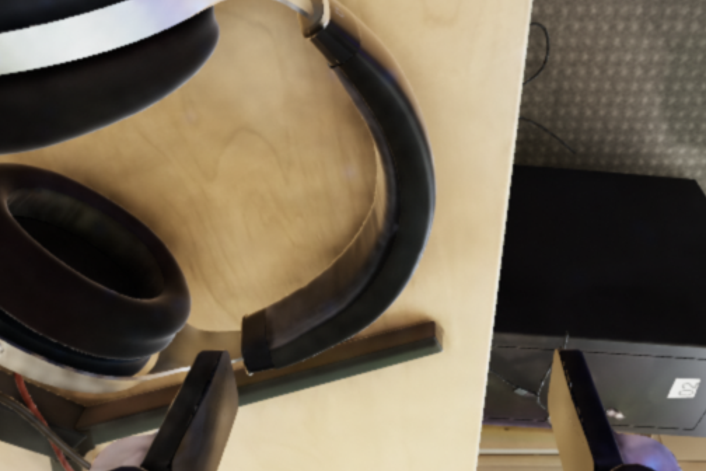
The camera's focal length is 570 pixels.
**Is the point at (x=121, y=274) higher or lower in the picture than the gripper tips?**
higher

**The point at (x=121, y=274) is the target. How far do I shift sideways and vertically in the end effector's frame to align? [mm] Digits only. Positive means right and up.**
-141, -48

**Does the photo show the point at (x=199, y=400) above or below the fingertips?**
below

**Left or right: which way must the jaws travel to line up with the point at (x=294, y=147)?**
left

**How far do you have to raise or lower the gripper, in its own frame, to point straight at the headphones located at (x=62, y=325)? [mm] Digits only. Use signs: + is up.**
-28

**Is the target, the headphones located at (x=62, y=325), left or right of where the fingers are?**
left

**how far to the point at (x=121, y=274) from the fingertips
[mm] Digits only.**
185

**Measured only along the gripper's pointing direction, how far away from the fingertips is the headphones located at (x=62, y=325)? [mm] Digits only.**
43

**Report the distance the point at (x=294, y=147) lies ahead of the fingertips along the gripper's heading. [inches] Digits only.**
5.0

